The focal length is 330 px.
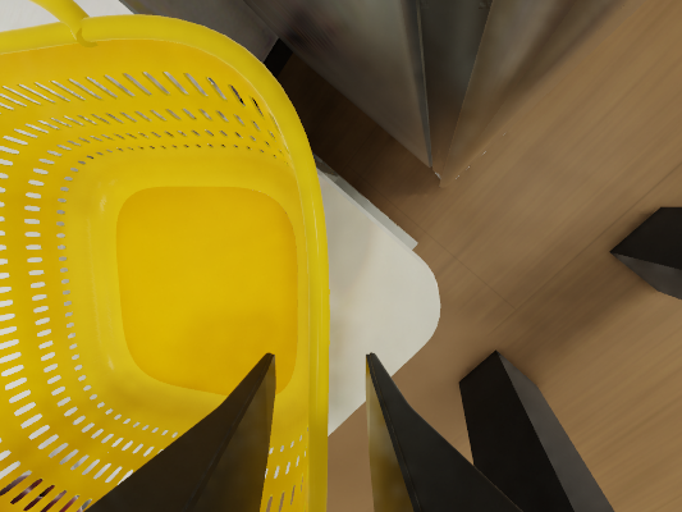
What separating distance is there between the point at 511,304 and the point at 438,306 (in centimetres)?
83.0

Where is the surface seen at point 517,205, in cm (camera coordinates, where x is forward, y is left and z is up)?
(83.6, -44.4, 12.8)

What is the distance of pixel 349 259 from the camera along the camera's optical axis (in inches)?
6.39

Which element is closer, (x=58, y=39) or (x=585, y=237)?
(x=58, y=39)

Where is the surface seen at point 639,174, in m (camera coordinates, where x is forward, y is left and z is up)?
(0.766, -0.684, 0.187)

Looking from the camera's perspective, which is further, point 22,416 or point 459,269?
point 459,269

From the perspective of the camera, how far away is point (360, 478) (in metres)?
1.061

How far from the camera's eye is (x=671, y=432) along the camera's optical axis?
2.706 ft

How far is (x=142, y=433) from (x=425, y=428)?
0.610ft

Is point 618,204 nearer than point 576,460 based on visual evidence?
No

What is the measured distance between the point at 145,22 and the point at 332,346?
145 mm

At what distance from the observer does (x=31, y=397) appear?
0.571 feet

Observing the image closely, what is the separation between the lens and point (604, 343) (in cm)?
83.3

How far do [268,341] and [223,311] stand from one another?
0.100 ft

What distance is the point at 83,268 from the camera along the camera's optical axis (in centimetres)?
19.1

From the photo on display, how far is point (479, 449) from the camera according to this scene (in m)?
0.655

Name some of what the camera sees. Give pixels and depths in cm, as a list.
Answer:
- yellow plastic basket [159, 261]: 18.8 cm

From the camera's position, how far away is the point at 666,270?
63.2 cm
